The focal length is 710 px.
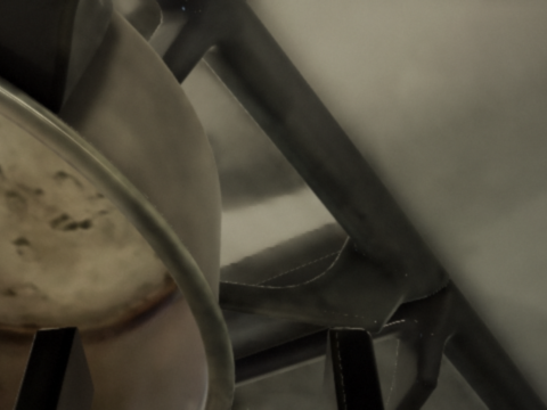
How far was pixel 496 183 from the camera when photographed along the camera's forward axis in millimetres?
206

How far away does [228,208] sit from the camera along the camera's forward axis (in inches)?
10.30

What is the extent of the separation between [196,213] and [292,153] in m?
0.065

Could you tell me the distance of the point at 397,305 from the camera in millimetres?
217

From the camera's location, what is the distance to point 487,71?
182 millimetres

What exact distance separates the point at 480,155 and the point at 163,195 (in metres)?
0.109

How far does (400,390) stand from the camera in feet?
0.783

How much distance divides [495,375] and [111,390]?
0.133m

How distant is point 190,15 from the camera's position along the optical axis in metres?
0.165

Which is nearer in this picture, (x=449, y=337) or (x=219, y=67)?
(x=219, y=67)

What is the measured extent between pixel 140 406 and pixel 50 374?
7.9 centimetres

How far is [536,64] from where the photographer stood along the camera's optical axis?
0.180 meters

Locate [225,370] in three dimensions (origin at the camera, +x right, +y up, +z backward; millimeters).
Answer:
(-9, -32, -135)

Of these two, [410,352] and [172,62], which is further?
[410,352]

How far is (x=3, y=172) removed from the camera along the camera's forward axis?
18.1 cm

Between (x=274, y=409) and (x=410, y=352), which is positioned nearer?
(x=410, y=352)

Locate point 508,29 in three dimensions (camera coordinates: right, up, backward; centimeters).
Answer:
(5.7, 4.3, -17.4)
